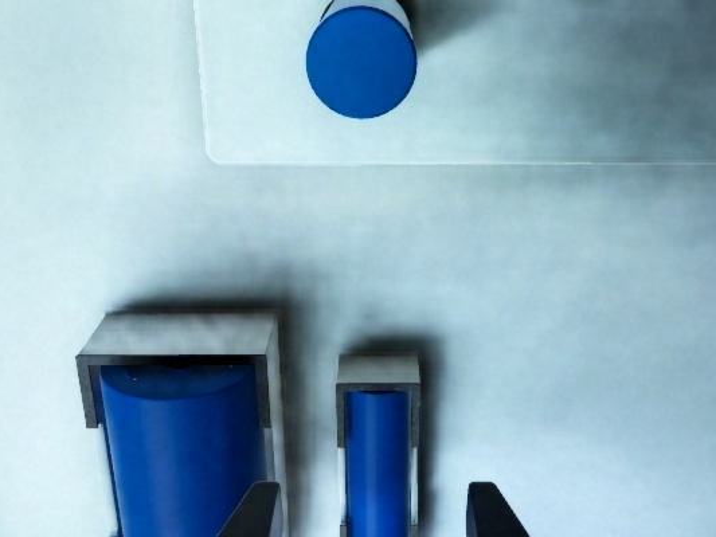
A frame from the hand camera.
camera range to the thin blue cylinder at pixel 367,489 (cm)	19.3
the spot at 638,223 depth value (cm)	18.2
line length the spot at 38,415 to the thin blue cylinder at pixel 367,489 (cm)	8.1
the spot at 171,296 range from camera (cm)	19.1
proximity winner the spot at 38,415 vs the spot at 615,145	spot at 615,145
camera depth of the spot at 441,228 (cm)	18.3
